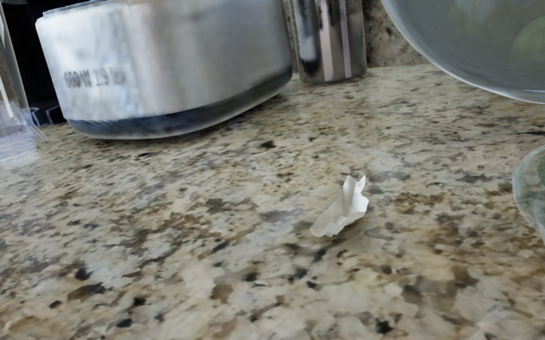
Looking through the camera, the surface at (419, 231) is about 18.9 cm away.
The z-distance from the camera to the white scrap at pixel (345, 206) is 21.4 cm.
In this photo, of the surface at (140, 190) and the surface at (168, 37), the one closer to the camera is the surface at (140, 190).
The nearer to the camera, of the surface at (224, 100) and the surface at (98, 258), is the surface at (98, 258).
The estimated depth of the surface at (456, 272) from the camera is 15.9 cm.
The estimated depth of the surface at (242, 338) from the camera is 14.6 cm.
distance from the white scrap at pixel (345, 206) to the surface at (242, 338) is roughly 9.0 cm
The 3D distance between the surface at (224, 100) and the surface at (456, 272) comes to 27.9 cm.
